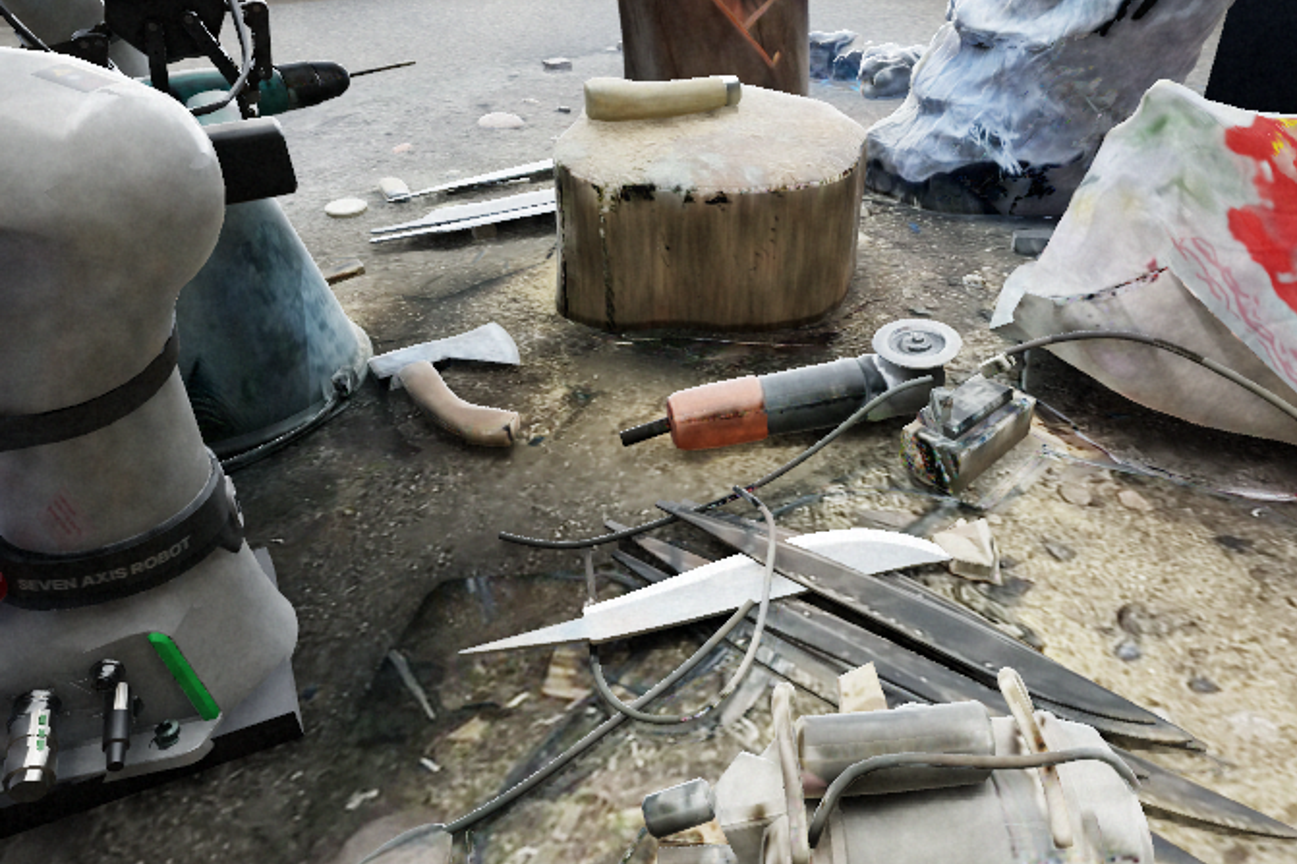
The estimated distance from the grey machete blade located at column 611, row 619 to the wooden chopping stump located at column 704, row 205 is 45 centimeters.
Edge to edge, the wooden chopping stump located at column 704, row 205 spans 31 centimeters.
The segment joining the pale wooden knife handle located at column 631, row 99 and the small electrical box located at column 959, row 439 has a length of 49 centimeters.
